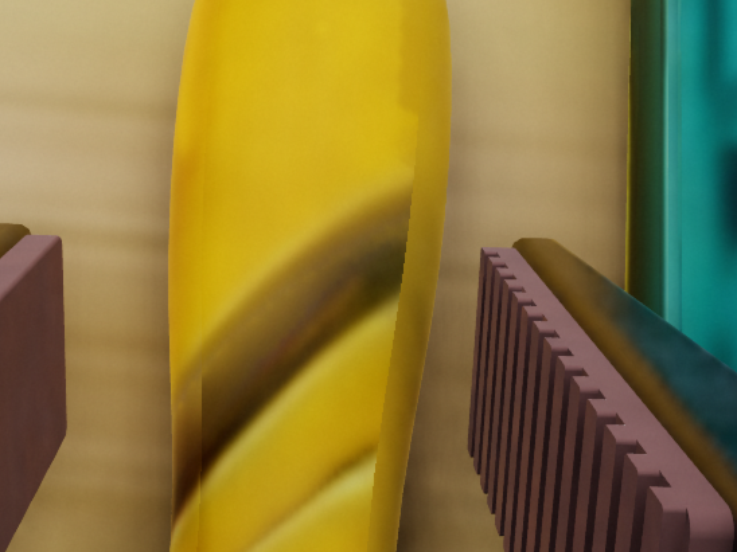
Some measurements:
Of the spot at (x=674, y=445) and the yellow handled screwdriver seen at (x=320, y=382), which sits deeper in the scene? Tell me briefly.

The yellow handled screwdriver seen at (x=320, y=382) lies farther out.

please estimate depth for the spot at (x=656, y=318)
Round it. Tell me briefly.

Close to 0.08 meters.

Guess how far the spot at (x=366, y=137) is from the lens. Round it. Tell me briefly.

It's 0.11 meters away.

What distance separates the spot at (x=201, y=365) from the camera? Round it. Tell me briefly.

Around 0.10 meters.

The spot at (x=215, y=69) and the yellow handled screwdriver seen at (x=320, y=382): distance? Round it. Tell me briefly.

Close to 0.03 meters.

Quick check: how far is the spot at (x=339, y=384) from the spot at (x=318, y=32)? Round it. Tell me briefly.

I get 0.03 meters.

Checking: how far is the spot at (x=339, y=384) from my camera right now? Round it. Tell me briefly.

Maybe 0.10 meters.

